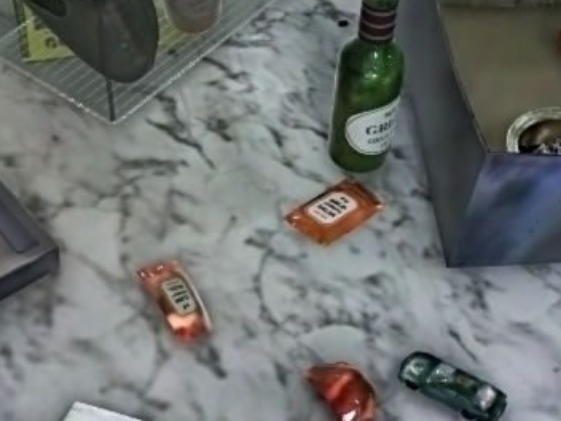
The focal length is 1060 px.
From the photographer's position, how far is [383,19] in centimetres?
73.3

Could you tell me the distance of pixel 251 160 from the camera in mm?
833

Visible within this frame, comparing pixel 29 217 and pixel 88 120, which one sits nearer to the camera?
pixel 29 217

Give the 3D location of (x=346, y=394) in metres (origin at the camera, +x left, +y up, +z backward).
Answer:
(-0.042, -0.117, -0.671)

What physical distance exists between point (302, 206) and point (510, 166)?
0.567 ft

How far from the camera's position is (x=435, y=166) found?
0.80 meters

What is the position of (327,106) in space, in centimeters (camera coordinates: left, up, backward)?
(-3.9, 8.6, -88.1)

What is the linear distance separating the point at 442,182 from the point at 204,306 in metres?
0.20

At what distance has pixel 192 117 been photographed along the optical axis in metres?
0.86

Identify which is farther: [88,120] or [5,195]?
[88,120]

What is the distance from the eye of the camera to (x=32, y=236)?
739 mm

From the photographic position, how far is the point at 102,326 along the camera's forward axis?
0.72 metres

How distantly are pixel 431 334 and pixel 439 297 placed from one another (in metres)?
0.03

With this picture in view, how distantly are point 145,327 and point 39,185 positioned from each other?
0.16 meters

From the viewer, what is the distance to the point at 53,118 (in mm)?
854

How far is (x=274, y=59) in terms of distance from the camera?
0.92m

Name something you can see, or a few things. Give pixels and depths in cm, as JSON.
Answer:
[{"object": "red sauce packet", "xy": [330, 211], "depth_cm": 79.2}, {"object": "green sauce bottle", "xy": [370, 90], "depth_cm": 76.3}, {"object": "clear organizer", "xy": [168, 19], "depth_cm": 83.5}]
